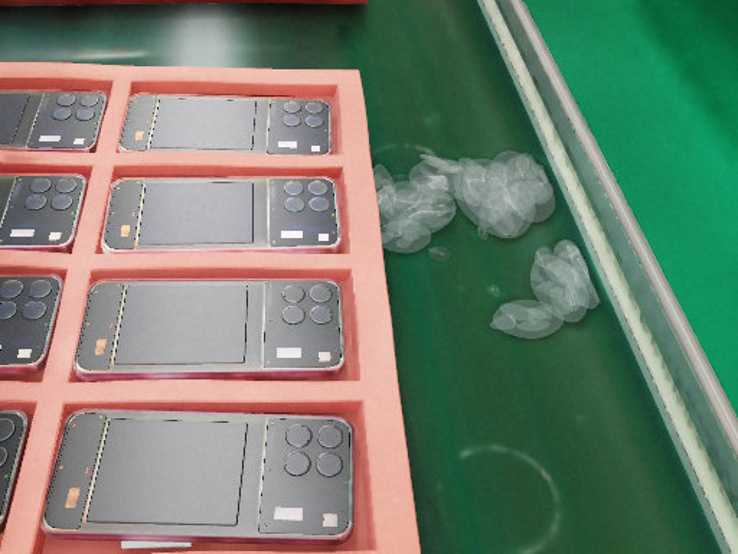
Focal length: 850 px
Question: For this image, determine the depth of the surface at (737, 181). (Unit: meters)
Answer: Around 0.708 metres

Question: Taking the surface at (485, 429) as the closer one, how much farther is the surface at (485, 93)? (Unit: meters)
Answer: Around 0.259 metres

Question: need distance the surface at (737, 181) to the surface at (485, 93)
(Unit: meters)
Answer: Around 0.244 metres

Question: Relative to the camera, is the surface at (528, 419) farther off than the surface at (474, 69)? Write 1 for yes and 0 for no.
Answer: 0

Question: Measure the surface at (528, 419) to the surface at (474, 69), straight line. (Unit: meters)
Answer: Around 0.408 metres

Question: Give the 3D distance separating the surface at (215, 69) and the surface at (485, 429). (Unit: meters)
Answer: Around 0.382 metres

Question: Checking: how far is the surface at (215, 69) from my camera right now? (Unit: meters)
Answer: Around 0.720 metres

